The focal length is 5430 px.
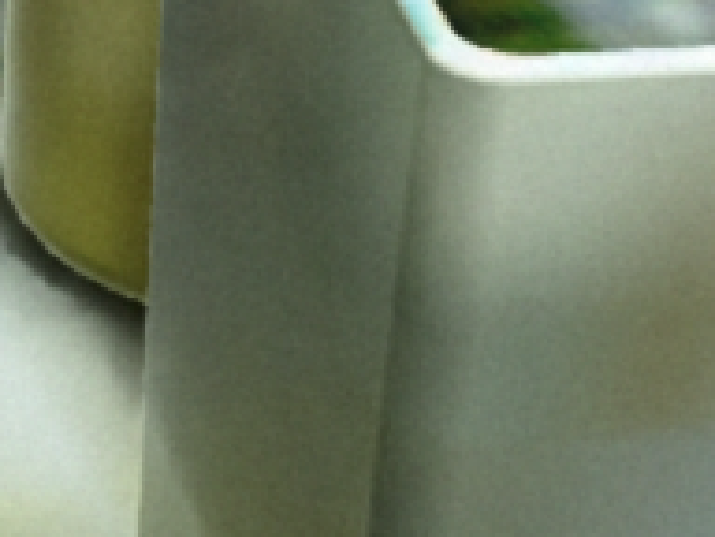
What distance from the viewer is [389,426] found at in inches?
12.51

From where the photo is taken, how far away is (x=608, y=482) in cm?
32.2

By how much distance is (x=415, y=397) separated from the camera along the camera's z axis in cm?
31.5

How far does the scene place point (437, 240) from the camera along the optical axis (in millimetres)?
309

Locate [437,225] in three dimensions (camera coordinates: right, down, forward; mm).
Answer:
(5, -2, 308)

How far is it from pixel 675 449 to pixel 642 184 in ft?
0.066

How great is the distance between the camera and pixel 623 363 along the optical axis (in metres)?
0.317

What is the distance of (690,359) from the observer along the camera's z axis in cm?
31.9

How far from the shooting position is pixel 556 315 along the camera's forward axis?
1.029ft

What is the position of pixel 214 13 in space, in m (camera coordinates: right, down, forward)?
(-0.009, -0.016, 0.350)

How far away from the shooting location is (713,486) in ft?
1.068

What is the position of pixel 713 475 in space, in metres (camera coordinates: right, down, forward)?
(0.021, 0.012, 0.325)

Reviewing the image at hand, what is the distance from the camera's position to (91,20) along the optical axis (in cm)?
43.7

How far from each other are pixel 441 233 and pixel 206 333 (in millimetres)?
53
